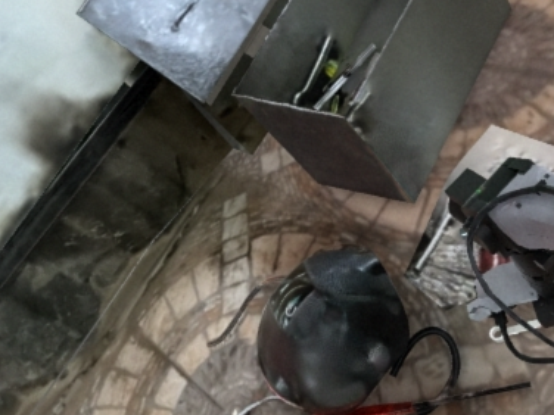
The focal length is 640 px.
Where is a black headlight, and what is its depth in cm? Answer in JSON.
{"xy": [317, 318], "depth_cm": 85.1}
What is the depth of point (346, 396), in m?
0.875
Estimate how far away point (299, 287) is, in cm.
92.4
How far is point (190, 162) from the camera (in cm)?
137.1
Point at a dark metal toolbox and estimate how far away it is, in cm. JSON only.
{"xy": [448, 13], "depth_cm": 102.5}
